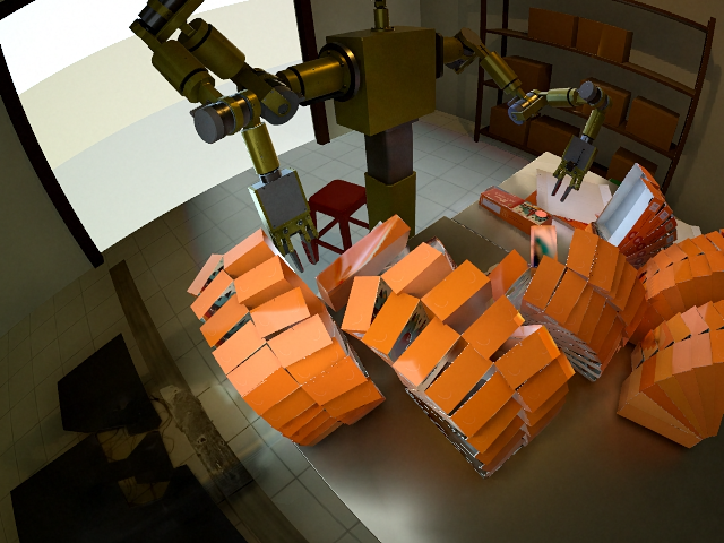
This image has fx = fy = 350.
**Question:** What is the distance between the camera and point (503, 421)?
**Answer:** 44.4 cm

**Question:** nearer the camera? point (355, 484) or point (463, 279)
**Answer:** point (463, 279)

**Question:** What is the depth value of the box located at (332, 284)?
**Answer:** 73.5 cm

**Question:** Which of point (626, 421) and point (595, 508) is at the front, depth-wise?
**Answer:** point (595, 508)

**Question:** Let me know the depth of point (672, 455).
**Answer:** 49.1 cm

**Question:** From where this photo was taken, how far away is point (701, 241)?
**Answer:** 57.6 cm

